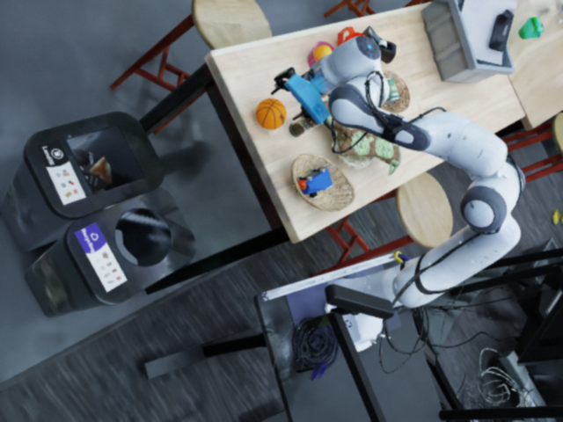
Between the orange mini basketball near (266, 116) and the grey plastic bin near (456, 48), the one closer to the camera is the orange mini basketball.
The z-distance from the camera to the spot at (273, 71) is 1.91 m.
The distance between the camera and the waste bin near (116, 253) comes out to 1.93 m.
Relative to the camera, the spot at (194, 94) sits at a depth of 1.94 m.
